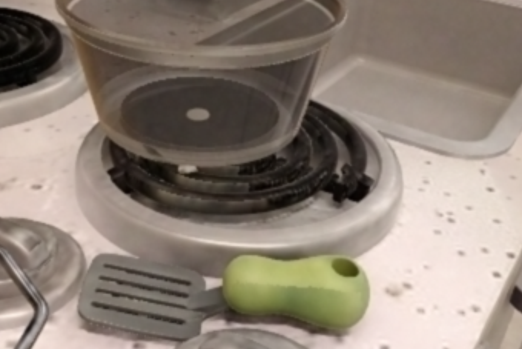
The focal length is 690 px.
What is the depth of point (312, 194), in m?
0.26
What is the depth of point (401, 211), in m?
0.28
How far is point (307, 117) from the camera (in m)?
0.30
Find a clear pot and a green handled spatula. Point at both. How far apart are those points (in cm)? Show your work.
Clear pot: pixel (201, 39), depth ≈ 31.4 cm
Green handled spatula: pixel (300, 285), depth ≈ 20.6 cm
Offset in the image plane ≈ 11.0 cm
Depth offset = 31.4 - 20.6 = 10.8 cm
Total distance = sqrt(offset in the image plane^2 + depth offset^2) = sqrt(11.0^2 + 10.8^2) = 15.4 cm
